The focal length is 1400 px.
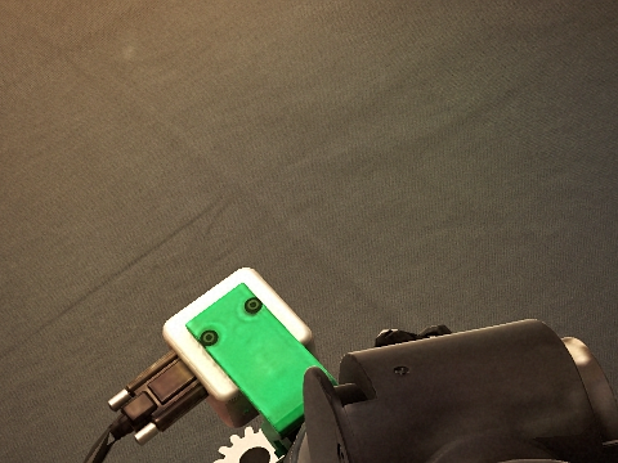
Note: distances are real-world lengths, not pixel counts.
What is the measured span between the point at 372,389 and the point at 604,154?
502 mm

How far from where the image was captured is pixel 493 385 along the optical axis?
327 millimetres

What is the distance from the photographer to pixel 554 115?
0.835m

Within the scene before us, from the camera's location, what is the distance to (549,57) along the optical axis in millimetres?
874

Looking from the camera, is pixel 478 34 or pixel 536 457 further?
pixel 478 34

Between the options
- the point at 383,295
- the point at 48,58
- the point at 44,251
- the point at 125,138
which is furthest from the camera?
the point at 48,58

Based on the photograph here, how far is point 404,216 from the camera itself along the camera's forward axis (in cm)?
81.3

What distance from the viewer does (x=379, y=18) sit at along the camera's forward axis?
95.7 centimetres

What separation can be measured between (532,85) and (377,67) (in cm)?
11.1

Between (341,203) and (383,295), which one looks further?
(341,203)

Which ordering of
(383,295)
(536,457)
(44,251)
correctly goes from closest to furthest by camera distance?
(536,457) → (383,295) → (44,251)

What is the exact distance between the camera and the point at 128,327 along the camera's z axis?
81.8cm

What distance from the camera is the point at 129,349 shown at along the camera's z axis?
0.805 metres

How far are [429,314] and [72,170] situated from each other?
0.305 metres

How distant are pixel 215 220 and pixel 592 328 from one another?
0.256 m

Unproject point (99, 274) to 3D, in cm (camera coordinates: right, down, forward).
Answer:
(-12.8, 2.6, 85.9)

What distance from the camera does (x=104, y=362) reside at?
0.803 m

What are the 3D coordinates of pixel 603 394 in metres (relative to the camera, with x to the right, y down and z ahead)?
(0.070, 0.039, 0.336)

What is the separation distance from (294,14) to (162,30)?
10.4 centimetres

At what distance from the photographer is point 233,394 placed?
19.04 inches

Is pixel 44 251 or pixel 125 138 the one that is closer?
pixel 44 251

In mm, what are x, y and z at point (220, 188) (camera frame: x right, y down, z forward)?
(-55, -27, 881)

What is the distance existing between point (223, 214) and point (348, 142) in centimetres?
9.0
